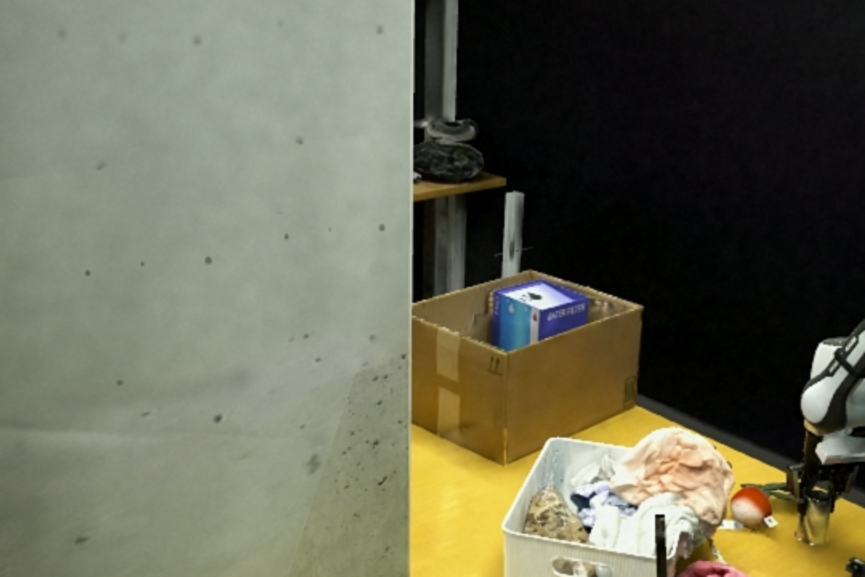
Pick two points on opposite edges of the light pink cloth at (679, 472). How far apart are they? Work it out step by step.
Physical size ≈ 20.2 cm
Opposite edges: (621, 458), (733, 485)
Size in the image = sqrt((733 - 621)^2 + (485 - 458)^2) = 115 px
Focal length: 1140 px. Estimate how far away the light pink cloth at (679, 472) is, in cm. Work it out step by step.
Distance = focal length * physical size / size in the image = 1140 * 20.2 / 115 = 200.2 cm
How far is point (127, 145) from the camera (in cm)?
141.3
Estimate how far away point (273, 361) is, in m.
1.66
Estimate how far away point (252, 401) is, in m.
1.65
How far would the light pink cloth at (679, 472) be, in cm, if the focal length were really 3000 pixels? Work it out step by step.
Distance = focal length * physical size / size in the image = 3000 * 20.2 / 115 = 527.0 cm
